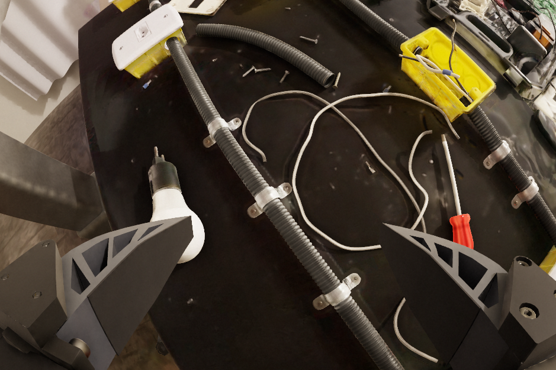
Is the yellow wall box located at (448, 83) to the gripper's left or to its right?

The yellow wall box located at (448, 83)? right.

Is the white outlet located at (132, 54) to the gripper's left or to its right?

The white outlet located at (132, 54)? left.

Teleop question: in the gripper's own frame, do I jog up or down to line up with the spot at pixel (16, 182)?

In the end effector's frame, the vertical direction toward the spot at pixel (16, 182) is down.

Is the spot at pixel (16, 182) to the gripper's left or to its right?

The spot at pixel (16, 182)? left.

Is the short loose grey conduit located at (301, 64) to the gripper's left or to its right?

The short loose grey conduit located at (301, 64)? right.

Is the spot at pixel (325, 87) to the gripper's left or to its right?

The spot at pixel (325, 87)? right.

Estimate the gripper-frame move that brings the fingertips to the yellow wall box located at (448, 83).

Move the gripper 0.206 m right, 0.086 m up and 0.207 m forward.

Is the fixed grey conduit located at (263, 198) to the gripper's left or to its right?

The fixed grey conduit located at (263, 198)? left.

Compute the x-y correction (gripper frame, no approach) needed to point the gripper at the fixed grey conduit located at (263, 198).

Shift 0.024 m left and 0.034 m down.

